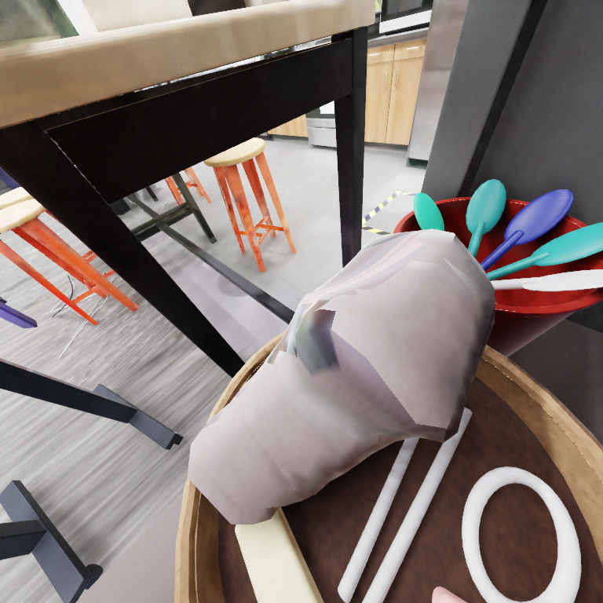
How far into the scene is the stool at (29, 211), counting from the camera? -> roughly 1041 mm
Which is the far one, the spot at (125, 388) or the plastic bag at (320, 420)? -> the spot at (125, 388)
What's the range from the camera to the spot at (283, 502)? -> roughly 71 mm
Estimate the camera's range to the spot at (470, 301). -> roughly 68 mm
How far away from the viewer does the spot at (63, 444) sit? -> roughly 1012 mm
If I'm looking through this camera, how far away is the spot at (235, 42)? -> roughly 264 mm
